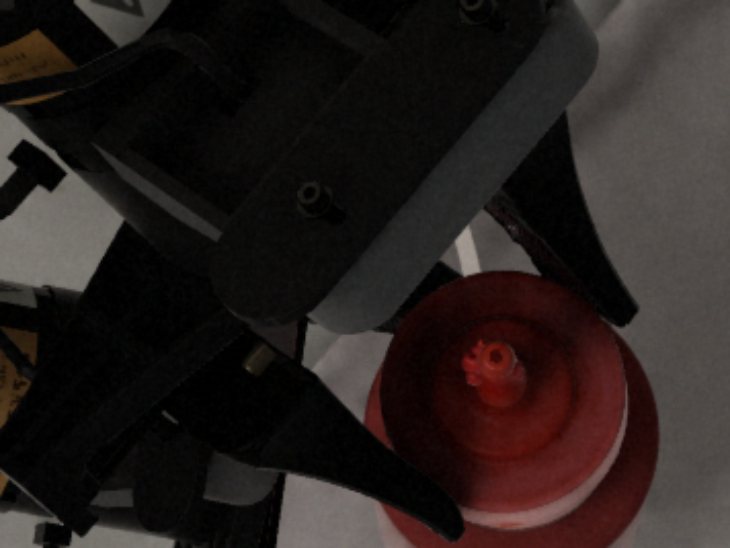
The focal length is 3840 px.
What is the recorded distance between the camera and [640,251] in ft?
3.665

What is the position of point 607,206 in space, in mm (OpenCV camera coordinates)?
(71, -20, 1120)

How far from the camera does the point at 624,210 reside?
1.120 m

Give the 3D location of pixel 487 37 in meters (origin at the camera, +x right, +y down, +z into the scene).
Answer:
(0.022, -0.042, 0.689)

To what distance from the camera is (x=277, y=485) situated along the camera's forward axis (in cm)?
97.2

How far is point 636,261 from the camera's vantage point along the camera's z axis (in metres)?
1.117

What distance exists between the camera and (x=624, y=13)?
1.119 meters

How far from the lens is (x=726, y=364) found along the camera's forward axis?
1.109 meters

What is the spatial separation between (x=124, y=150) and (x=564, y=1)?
8.8 centimetres

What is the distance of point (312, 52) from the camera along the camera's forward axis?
715 millimetres

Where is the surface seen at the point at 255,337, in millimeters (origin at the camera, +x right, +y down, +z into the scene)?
(-22, 13, 775)

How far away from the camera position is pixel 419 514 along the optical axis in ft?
2.627

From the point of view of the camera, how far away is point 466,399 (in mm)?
812
